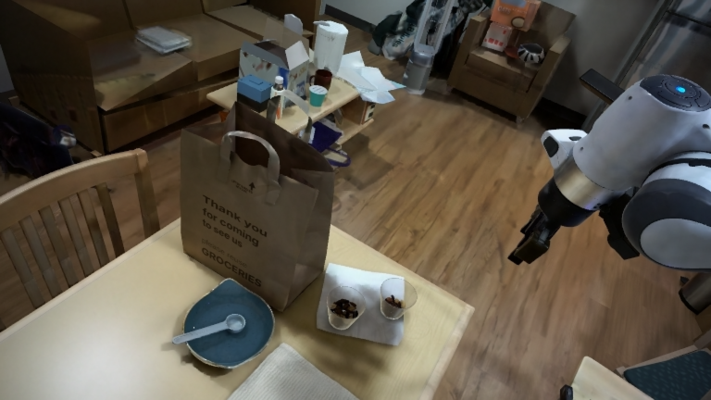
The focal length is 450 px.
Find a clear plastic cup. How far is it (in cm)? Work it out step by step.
Location: (334, 293)
Opposite edges: (328, 320), (358, 290)
Apparent size = √((358 - 328)² + (320 - 290)²) = 42 px
Actual size ≈ 9.3 cm
Depth = focal length · actual size / apparent size = 450 · 9.3 / 42 = 99.6 cm
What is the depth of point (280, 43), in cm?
239.8
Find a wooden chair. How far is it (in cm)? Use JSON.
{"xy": [21, 195], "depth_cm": 99.6}
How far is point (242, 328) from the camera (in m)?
0.953
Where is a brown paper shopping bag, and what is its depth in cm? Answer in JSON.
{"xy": [254, 186], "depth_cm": 87.2}
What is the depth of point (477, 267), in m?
2.414
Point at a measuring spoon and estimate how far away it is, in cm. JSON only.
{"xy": [235, 323], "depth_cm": 97.4}
